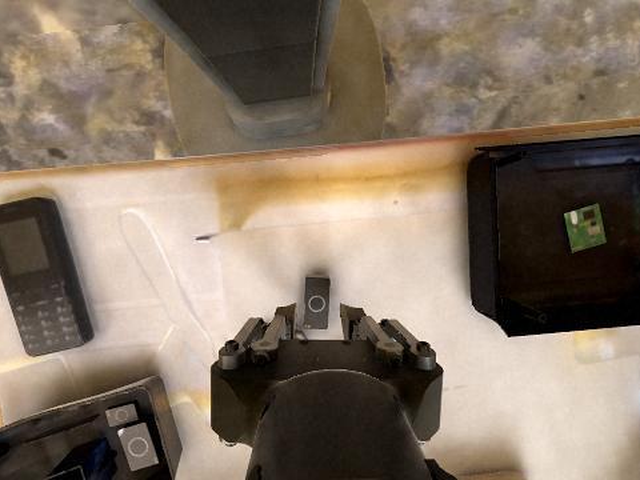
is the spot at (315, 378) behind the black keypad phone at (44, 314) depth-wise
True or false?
False
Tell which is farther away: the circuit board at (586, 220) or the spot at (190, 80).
The spot at (190, 80)
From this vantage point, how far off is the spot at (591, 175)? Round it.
~9in
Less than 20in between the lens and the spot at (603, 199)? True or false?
True
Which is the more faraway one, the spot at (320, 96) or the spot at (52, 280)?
The spot at (320, 96)
